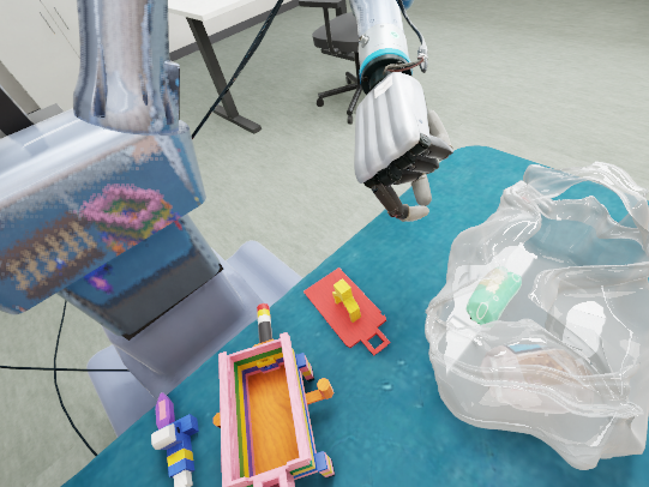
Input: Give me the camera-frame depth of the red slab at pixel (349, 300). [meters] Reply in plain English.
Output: 0.480 meters or so.
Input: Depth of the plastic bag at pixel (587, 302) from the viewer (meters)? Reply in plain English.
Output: Close to 0.388 meters.
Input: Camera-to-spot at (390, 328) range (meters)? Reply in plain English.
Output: 0.488 meters or so.
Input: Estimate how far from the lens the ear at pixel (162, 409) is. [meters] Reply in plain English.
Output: 0.460 meters, roughly.
